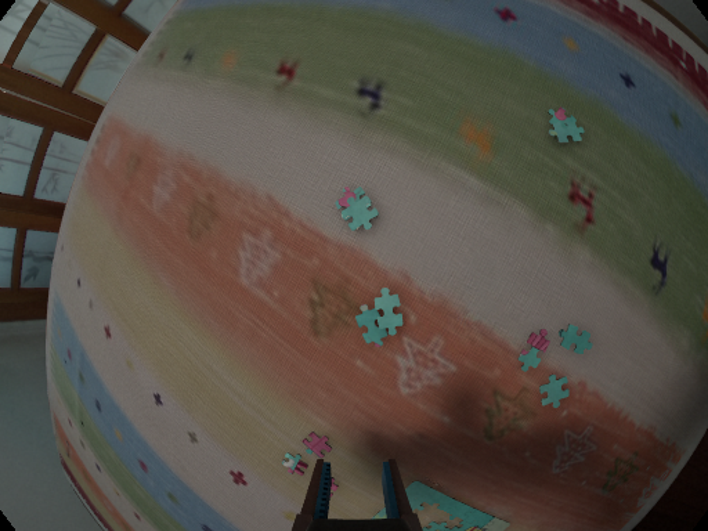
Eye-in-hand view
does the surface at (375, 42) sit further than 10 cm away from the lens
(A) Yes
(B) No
(A) Yes
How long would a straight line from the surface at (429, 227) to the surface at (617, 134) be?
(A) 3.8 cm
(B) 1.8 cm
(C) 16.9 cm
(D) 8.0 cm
(C) 16.9 cm
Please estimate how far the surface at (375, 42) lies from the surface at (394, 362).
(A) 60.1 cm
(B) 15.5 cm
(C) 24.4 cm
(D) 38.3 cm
(C) 24.4 cm
